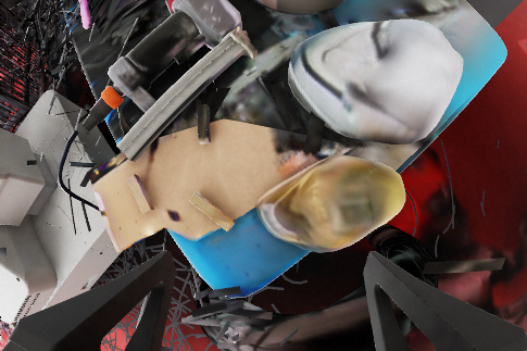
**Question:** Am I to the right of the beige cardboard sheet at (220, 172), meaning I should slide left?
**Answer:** Yes.

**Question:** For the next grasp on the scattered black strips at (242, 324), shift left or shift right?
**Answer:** left

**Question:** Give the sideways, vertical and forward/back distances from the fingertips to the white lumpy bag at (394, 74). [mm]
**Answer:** right: 117, up: 76 and forward: 161

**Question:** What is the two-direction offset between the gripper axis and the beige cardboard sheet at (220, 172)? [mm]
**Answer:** left: 53 and down: 24

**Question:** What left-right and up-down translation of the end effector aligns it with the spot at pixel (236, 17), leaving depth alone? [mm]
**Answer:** left: 41 and up: 132

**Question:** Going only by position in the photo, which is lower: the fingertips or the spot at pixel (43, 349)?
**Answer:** The spot at pixel (43, 349).

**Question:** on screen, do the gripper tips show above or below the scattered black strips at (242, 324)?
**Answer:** Above.

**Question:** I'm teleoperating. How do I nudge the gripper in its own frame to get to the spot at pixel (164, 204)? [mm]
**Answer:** left: 112, down: 52 and forward: 133

